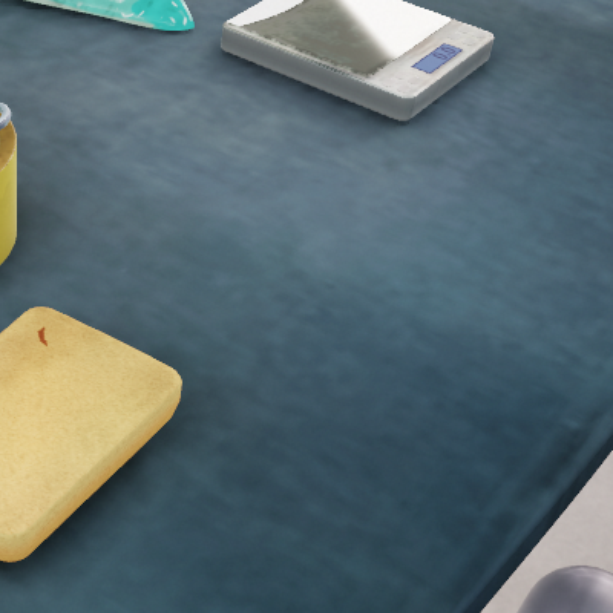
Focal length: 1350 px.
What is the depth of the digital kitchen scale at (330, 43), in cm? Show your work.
True span ≈ 13.0 cm
Edge pixels: (251, 7), (459, 81)
Span in pixels = √((459 − 251)² + (81 − 7)²) = 221 px
Distance = focal length × true span / span in pixels = 1350 × 13.0 / 221 = 79.4 cm
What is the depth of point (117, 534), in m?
0.505
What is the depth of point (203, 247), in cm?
64.7
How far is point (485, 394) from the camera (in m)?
0.576
